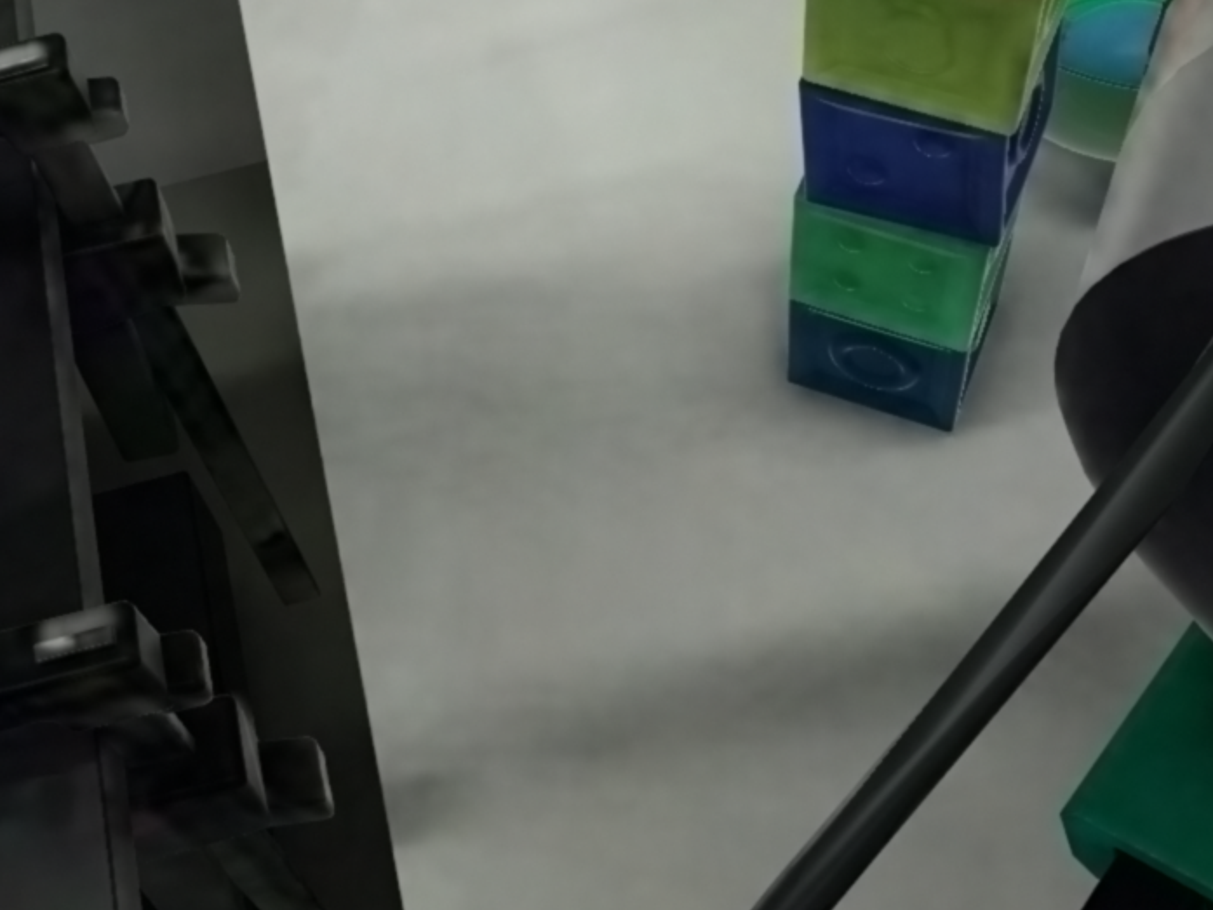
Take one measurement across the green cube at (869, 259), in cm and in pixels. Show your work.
Real size ≈ 6.4 cm
Endpoints: (790, 254), (998, 269)
Size in the image = √((998 - 790)² + (269 - 254)²) = 209 px
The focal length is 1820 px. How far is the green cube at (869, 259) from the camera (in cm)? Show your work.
Distance = focal length · real size / size in the image = 1820 · 6.4 / 209 = 55.7 cm
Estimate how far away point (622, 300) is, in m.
0.63
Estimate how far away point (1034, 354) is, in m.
0.59
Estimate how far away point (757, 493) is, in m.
0.58
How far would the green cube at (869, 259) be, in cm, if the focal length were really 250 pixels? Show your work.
Distance = focal length · real size / size in the image = 250 · 6.4 / 209 = 7.7 cm
